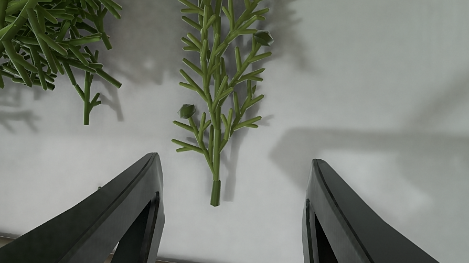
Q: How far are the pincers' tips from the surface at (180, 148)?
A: around 38 millimetres
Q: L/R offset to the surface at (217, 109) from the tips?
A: 8 millimetres to the left
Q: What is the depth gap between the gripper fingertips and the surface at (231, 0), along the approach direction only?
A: around 48 millimetres
